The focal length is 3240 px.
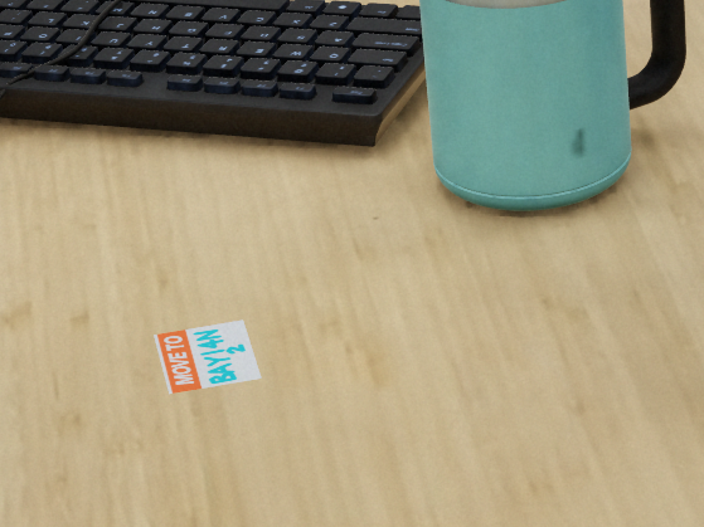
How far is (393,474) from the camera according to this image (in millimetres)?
1257

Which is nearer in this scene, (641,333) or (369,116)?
(641,333)

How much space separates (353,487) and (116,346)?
16.0 centimetres

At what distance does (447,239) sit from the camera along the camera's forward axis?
1.423 meters

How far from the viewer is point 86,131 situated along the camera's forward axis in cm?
155.2

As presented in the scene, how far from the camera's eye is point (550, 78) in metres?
1.401

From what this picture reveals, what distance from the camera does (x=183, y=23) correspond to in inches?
62.78

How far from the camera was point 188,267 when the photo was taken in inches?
56.00

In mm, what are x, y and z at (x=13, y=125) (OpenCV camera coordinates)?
(-163, -67, 1566)

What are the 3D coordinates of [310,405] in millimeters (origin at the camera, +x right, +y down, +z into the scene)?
(-17, 57, 1309)

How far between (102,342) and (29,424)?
0.068 meters

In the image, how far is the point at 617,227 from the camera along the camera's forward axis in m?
1.419

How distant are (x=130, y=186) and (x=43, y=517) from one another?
27.8 cm

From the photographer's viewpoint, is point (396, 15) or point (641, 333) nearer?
point (641, 333)

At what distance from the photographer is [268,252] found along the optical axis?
1428 millimetres

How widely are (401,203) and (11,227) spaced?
0.177 metres

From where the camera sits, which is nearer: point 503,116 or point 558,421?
point 558,421
